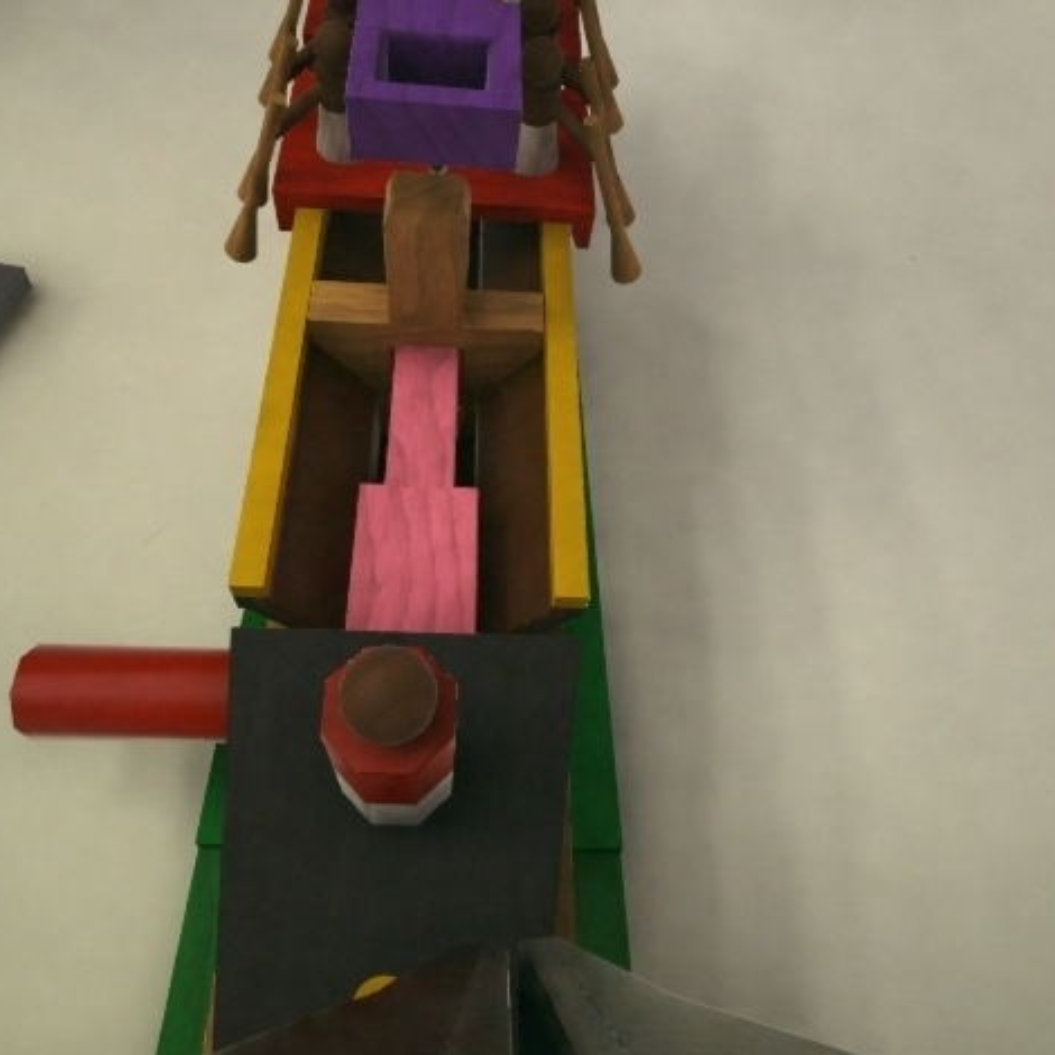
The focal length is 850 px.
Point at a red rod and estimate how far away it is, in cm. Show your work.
Pixel: (39, 699)
Edge pixels: (117, 740), (119, 644)
Size in the image = √((119 − 117)² + (740 − 644)²) = 96 px
Actual size ≈ 1.7 cm
Depth = focal length × actual size / size in the image = 850 × 1.7 / 96 = 15.1 cm
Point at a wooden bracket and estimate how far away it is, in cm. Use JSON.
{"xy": [402, 306], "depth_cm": 15.3}
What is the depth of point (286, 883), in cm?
10.3
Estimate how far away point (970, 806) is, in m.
0.197
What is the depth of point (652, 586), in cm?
22.8
